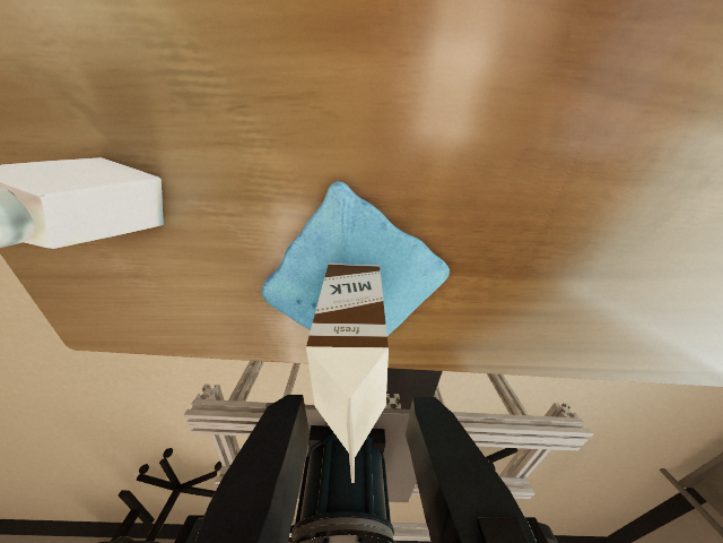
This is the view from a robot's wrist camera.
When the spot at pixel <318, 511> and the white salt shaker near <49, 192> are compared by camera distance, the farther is the spot at pixel <318, 511>.
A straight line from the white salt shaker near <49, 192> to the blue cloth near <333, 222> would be 12.7 centimeters long.
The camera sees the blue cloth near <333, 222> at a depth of 15.0 centimeters.
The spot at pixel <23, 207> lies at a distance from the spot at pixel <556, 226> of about 28.2 centimeters.
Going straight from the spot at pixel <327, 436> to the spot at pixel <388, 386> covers 40.0 centimeters.
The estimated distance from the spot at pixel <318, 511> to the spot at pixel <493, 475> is 21.8 centimeters.
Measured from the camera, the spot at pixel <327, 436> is 25.0 centimeters away.
